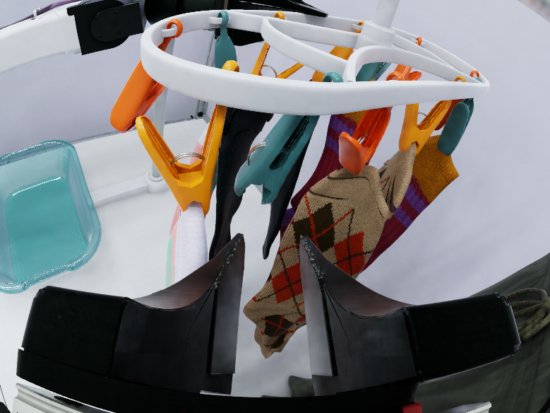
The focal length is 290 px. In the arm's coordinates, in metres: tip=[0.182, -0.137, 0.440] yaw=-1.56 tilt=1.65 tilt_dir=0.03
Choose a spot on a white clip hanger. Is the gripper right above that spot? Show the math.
White clip hanger: at (378, 37)
Going straight down, the gripper lands at: (202, 369)
Gap right in the image ≈ 0.045 m
Gap up in the image ≈ 0.102 m
Image right, in the arm's axes = (cos(yaw), sin(yaw)) = (cos(-1.56), sin(-1.56)) = (0.011, -1.000)
Image up, in the arm's axes = (-sin(yaw), cos(yaw)) = (1.000, 0.011)
Move = gap right × image right + gap up × image up = 0.045 × (0.011, -1.000) + 0.102 × (1.000, 0.011) = (0.102, -0.044) m
Goal = tip + move = (0.182, -0.137) + (0.102, -0.044) = (0.284, -0.181) m
Distance to move = √(0.102² + (-0.044)²) = 0.111 m
Lined up (within 0.02 m)? 0.111 ≥ 0.02, so no
